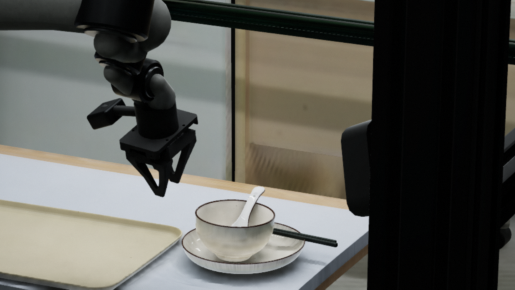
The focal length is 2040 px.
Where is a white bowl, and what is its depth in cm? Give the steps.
Location: (220, 219)
Endpoints: (196, 230), (273, 230)
Span in pixels = 273 - 196 = 77 px
True span ≈ 11.1 cm
Distance = focal length * true span / span in pixels = 2040 * 11.1 / 77 = 294.1 cm
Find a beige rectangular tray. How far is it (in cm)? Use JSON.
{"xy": [71, 261], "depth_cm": 298.0}
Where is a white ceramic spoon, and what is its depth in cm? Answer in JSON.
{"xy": [253, 198], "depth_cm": 301.9}
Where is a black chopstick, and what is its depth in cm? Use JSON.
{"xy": [308, 239], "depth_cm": 298.3}
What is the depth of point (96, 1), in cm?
236.0
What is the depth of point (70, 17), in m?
2.387
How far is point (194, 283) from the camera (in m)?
2.907
